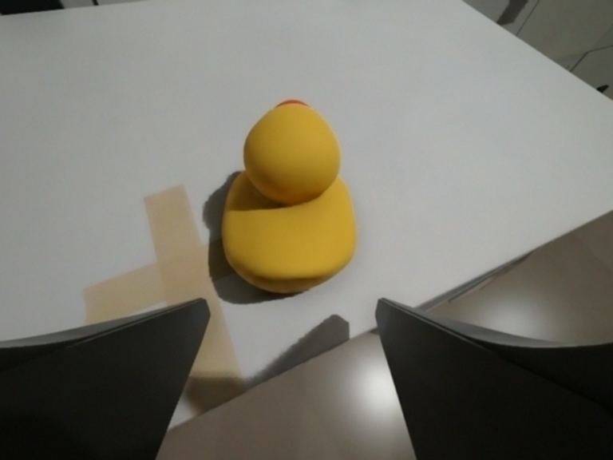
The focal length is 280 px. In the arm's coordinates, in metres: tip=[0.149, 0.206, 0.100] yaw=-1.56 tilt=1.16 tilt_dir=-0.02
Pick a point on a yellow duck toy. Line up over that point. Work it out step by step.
Yellow duck toy: at (294, 167)
Where the gripper would land: (291, 317)
Gap right in the picture: about -0.002 m
Gap up in the picture: about 0.045 m
Picture right, in the arm's axes = (cos(yaw), sin(yaw)) = (cos(-1.56), sin(-1.56)) = (0.011, -1.000)
Picture up, in the arm's axes = (-sin(yaw), cos(yaw)) = (1.000, 0.011)
Move = gap right * picture right + gap up * picture up = -0.002 * (0.011, -1.000) + 0.045 * (1.000, 0.011) = (0.045, 0.002) m
Target = tip + move = (0.149, 0.206) + (0.045, 0.002) = (0.194, 0.208) m
Distance to move = sqrt(0.045^2 + 0.002^2) = 0.045 m
Lined up already (within 0.02 m)? 0.045 >= 0.02, so no
